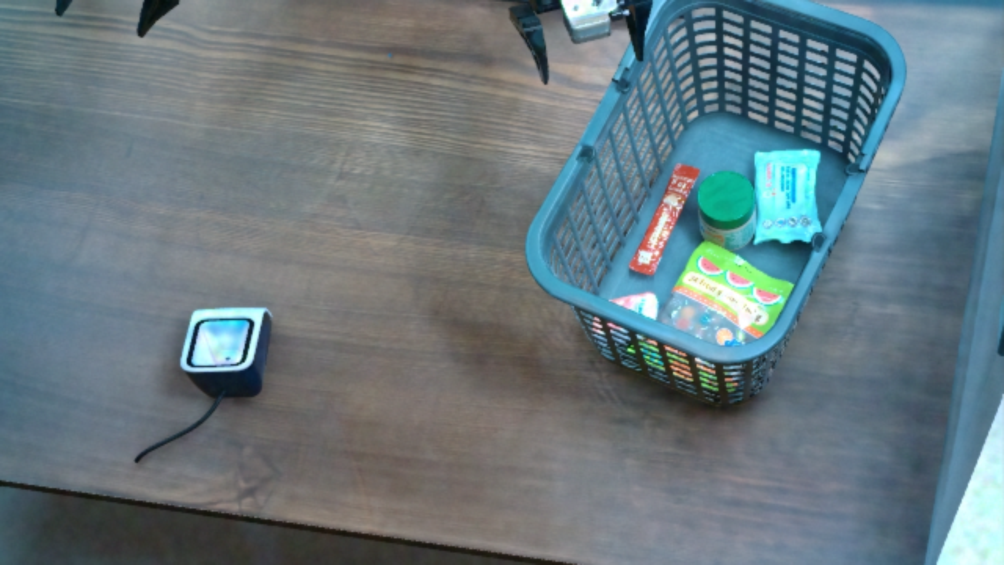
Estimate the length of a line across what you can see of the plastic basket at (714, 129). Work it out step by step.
Physical span ≈ 30.5 cm
Edges: (589, 119), (837, 238)
Apparent span = √((837 - 589)² + (238 - 119)²) = 275 px
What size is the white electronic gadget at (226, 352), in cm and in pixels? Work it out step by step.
Physical span ≈ 10.9 cm
Edges: (226, 307), (226, 398)
Apparent span = 398 - 307 = 91 px
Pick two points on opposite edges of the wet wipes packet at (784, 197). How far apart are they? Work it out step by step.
Physical span ≈ 7.1 cm
Edges: (756, 197), (815, 197)
Apparent span = 815 - 756 = 59 px
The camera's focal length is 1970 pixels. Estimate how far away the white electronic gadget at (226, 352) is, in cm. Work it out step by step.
Depth = focal length × physical span / apparent span = 1970 × 10.9 / 91 = 236.0 cm
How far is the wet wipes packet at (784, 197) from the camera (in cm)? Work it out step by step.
Depth = focal length × physical span / apparent span = 1970 × 7.1 / 59 = 237.1 cm
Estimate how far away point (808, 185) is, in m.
2.346
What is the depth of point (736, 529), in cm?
223.8
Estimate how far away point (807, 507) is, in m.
2.238
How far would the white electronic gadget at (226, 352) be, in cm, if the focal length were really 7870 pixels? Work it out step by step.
Depth = focal length × physical span / apparent span = 7870 × 10.9 / 91 = 942.7 cm
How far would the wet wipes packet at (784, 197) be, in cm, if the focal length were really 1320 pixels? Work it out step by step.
Depth = focal length × physical span / apparent span = 1320 × 7.1 / 59 = 158.8 cm
